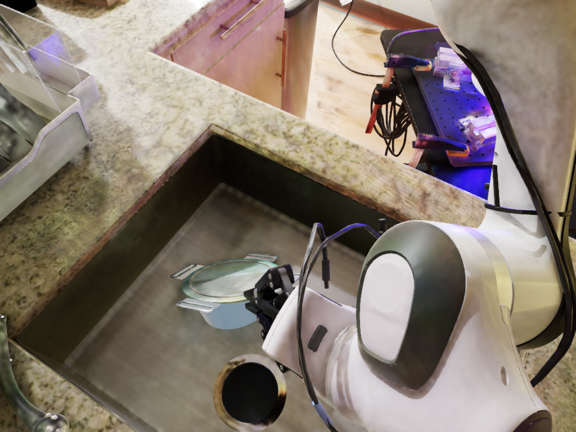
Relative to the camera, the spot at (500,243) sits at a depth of 28.8 cm.
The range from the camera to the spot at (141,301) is 63.0 cm.
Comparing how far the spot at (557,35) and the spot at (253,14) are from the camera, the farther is the spot at (253,14).
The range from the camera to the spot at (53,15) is 77.1 cm.
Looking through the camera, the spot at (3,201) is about 48.6 cm away.
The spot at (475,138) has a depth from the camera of 75.4 cm.
